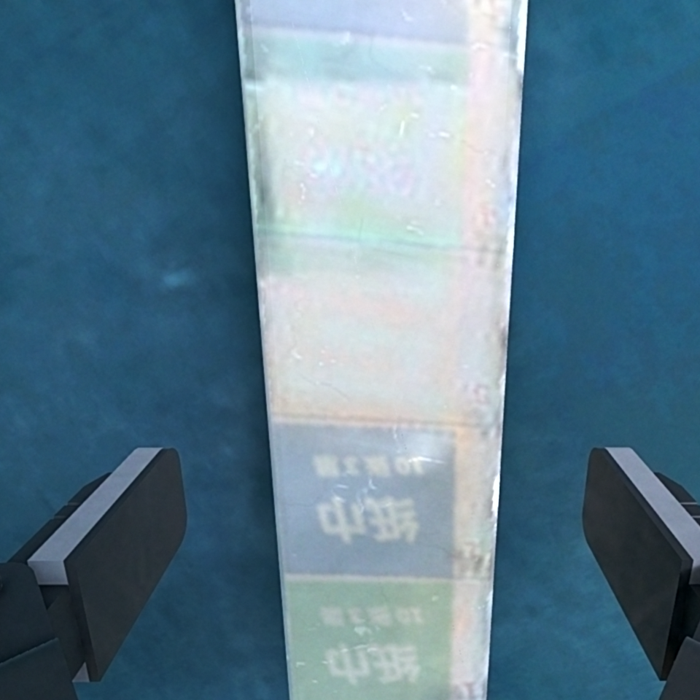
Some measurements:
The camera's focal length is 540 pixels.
Question: Is the gripper going to be short of point (408, 304) even after moving 11 centimetres in the direction it points?
(A) No
(B) Yes
Answer: A

Question: To aim at point (408, 304), must I shift up or down in what my camera sees?
(A) down
(B) up
Answer: B

Question: Which direction and how far sideways to align the fingertips with point (408, 304) (cm)?
Answer: 0.6 centimetres right

Question: What's the left-right separation from the fingertips to point (117, 309)?
(A) 10.5 centimetres left
(B) 10.5 centimetres right
Answer: A

Question: Tell me the sideways distance I'd have to cover to line up with point (539, 38).
(A) 5.0 centimetres left
(B) 5.0 centimetres right
Answer: B

Question: Forward gap along the gripper's axis between gripper tips and point (117, 309)?
(A) 1.0 centimetres
(B) 2.1 centimetres
(C) 9.7 centimetres
(D) 4.5 centimetres
Answer: C

Question: What is the depth gap between the gripper fingertips and point (539, 38), along the approach direction only?
(A) 6.0 centimetres
(B) 9.7 centimetres
Answer: B

